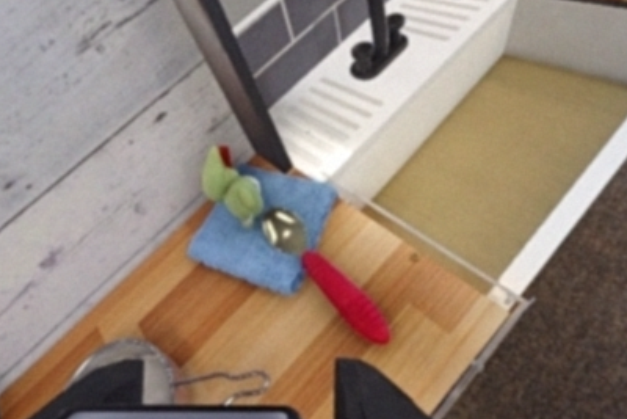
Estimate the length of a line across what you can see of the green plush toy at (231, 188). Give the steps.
Physical size ≈ 6.5 cm
Edge pixels: (206, 158), (256, 217)
Size in pixels = √((256 - 206)² + (217 - 158)²) = 77 px
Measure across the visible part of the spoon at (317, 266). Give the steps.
Physical size ≈ 13.2 cm
Edge pixels: (266, 211), (389, 342)
Size in pixels = √((389 - 266)² + (342 - 211)²) = 180 px
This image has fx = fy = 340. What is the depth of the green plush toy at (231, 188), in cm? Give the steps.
Distance from the camera = focal length × physical size / size in pixels = 340 × 6.5 / 77 = 28.7 cm
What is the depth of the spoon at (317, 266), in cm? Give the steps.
Distance from the camera = focal length × physical size / size in pixels = 340 × 13.2 / 180 = 24.9 cm
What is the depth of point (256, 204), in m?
0.281
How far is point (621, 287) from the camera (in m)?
0.622
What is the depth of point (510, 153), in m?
0.374
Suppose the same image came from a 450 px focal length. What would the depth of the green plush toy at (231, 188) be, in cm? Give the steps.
Distance from the camera = focal length × physical size / size in pixels = 450 × 6.5 / 77 = 38.0 cm
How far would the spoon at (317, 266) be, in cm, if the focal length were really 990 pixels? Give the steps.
Distance from the camera = focal length × physical size / size in pixels = 990 × 13.2 / 180 = 72.6 cm
